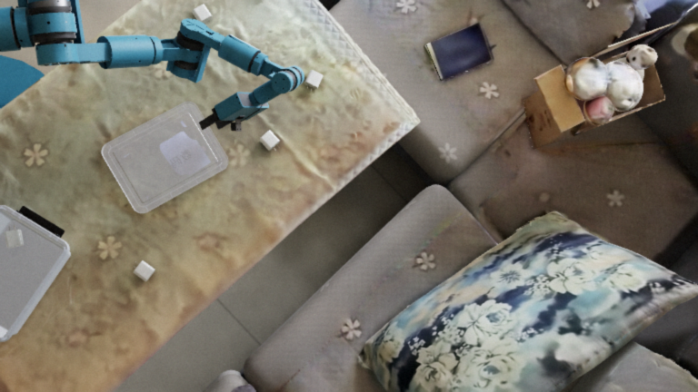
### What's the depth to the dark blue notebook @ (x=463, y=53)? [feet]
9.3 feet

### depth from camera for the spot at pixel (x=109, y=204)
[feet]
7.3 feet

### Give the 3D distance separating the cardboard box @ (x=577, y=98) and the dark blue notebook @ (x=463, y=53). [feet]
1.6 feet

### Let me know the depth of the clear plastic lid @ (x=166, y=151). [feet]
7.5 feet

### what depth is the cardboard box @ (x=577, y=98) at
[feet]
8.3 feet

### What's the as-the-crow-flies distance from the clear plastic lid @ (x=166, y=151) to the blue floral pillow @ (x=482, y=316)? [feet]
3.5 feet

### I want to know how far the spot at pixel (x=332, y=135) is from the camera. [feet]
7.8 feet

